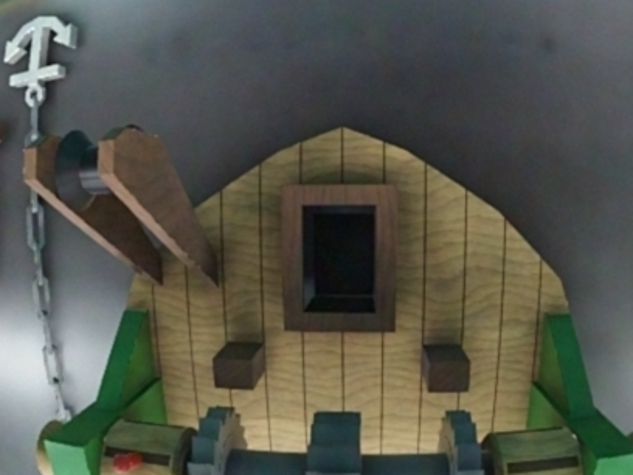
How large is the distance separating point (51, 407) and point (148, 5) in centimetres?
29.7

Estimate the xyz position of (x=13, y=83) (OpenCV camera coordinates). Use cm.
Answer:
(-22.1, -11.1, 28.5)

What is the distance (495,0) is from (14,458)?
0.505 metres

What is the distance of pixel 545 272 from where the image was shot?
0.754ft

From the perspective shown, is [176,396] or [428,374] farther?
[176,396]

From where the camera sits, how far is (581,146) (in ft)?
0.847

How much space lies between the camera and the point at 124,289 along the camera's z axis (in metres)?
0.297

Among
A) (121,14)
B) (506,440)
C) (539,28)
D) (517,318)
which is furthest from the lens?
(121,14)

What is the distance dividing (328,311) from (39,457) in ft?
0.528

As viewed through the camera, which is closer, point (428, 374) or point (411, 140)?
point (428, 374)

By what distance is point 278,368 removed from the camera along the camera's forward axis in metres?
0.249

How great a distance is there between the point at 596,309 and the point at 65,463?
12.13 inches

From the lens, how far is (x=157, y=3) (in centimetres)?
28.0

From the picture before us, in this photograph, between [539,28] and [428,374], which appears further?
[539,28]

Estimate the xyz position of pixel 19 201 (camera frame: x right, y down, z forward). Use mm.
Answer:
(-218, -27, 302)

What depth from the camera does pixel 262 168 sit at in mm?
242

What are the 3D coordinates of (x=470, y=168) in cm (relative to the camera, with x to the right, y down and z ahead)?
(9.0, -4.1, 26.7)

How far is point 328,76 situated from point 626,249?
0.217 metres

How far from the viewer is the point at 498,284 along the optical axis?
23.3cm

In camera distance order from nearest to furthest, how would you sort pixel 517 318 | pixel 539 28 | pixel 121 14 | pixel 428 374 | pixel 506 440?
1. pixel 506 440
2. pixel 428 374
3. pixel 517 318
4. pixel 539 28
5. pixel 121 14

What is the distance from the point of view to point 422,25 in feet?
0.864

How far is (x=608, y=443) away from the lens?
158 millimetres

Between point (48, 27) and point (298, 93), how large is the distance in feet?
0.636
